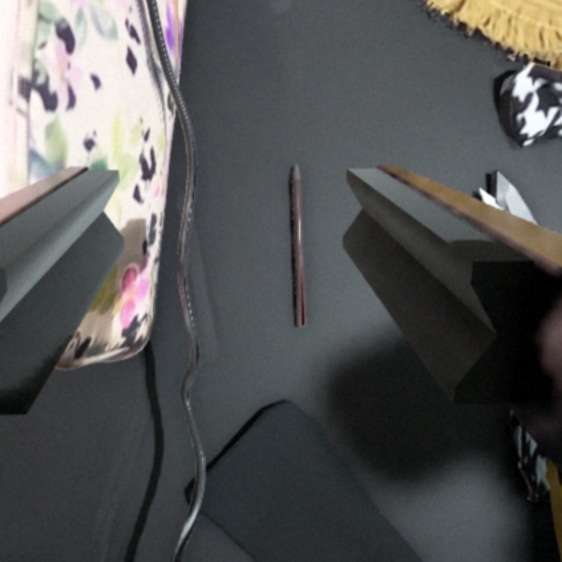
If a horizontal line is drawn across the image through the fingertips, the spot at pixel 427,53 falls above it.
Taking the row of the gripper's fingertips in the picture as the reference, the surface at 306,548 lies below it.
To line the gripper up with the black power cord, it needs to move 0.018 meters to the left.
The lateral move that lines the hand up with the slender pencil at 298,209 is 0.039 meters to the right.
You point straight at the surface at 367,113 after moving 0.083 meters to the right and 0.011 meters up.
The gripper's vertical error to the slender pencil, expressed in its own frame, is 0.040 meters down.
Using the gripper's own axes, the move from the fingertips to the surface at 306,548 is 0.039 meters to the right, 0.208 meters down and 0.082 meters forward.
